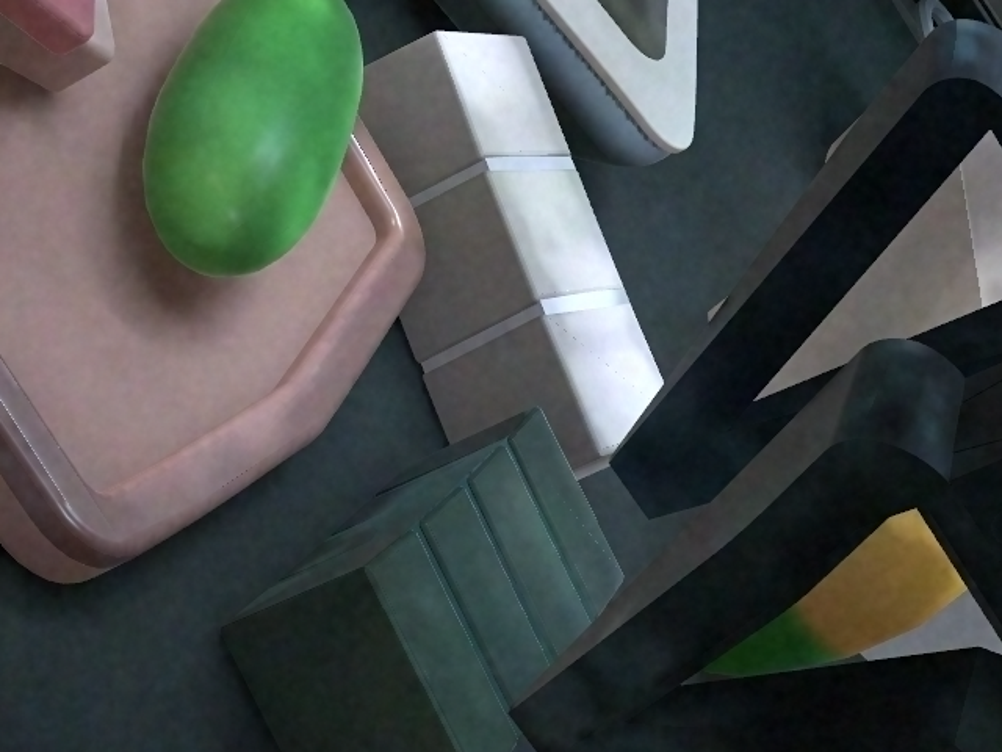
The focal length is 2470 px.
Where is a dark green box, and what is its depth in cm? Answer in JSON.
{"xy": [459, 545], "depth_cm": 41.4}
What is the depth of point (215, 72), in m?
0.408
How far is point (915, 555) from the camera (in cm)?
52.0
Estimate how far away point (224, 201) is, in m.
0.395
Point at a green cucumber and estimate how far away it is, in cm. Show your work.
Pixel: (245, 112)
Edges: (156, 98), (342, 160)
Size in the image = √((342 - 156)² + (160 - 98)²) = 196 px
Actual size ≈ 3.4 cm
Depth = focal length × actual size / size in the image = 2470 × 3.4 / 196 = 42.8 cm
